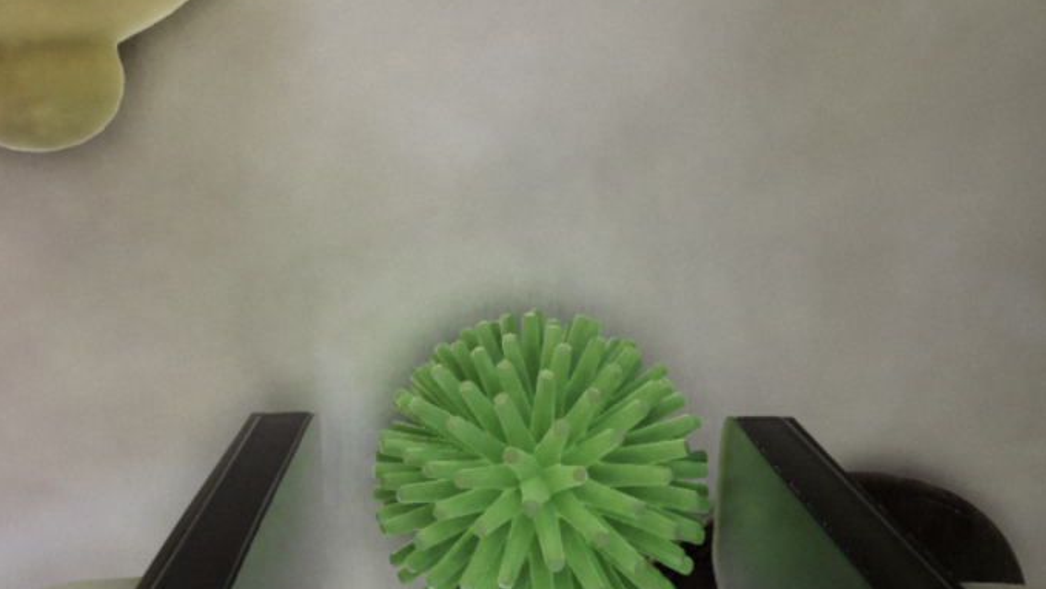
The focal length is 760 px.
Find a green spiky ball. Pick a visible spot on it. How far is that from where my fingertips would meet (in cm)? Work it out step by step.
Where the fingertips would meet: pixel (517, 486), depth ≈ 9.0 cm
Green spiky ball: pixel (515, 454), depth ≈ 7.4 cm
Forward = object depth - fingertip depth = 7.4 - 9.0 = -1.6 cm
Right of the fingertips ≈ -0.1 cm
Down from the fingertips ≈ -0.7 cm
Total distance = sqrt(forward^2 + right^2 + down^2) = sqrt((-1.6)^2 + (-0.1)^2 + (-0.7)^2) = 1.7 cm
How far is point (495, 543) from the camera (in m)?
0.08
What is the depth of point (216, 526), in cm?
6.1
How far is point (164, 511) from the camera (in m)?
0.10
